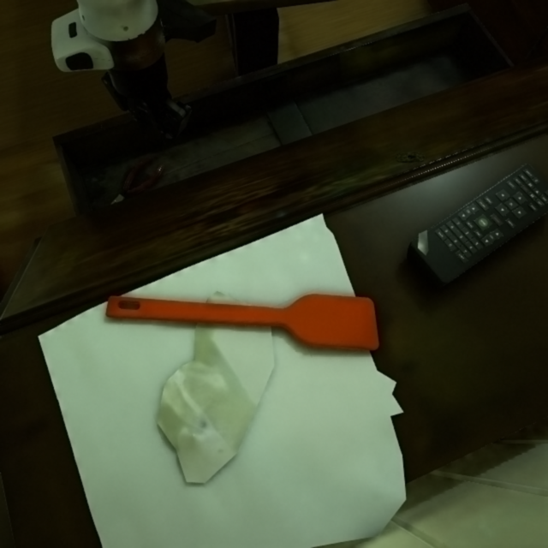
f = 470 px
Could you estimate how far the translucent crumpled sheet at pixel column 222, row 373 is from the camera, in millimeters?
436 mm
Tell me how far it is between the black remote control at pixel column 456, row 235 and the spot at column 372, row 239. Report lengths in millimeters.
83 mm
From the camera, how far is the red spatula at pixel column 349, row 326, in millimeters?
447 mm
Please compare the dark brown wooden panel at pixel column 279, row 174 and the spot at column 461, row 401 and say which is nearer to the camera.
the spot at column 461, row 401
